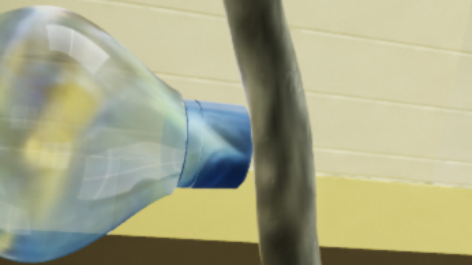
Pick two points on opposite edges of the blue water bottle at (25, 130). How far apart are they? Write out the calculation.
True span ≈ 7.4 cm
Endpoints: (25, 6), (25, 262)
Span in the image = 262 − 6 = 256 px
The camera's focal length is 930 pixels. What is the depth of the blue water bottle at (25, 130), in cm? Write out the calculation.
Distance from the camera = focal length × true span ÷ span in the image = 930 × 7.4 ÷ 256 = 26.9 cm
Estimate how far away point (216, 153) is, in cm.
29.5
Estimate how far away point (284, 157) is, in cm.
20.1
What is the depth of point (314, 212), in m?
0.202
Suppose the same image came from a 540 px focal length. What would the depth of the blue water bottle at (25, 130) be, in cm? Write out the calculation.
Distance from the camera = focal length × true span ÷ span in the image = 540 × 7.4 ÷ 256 = 15.6 cm
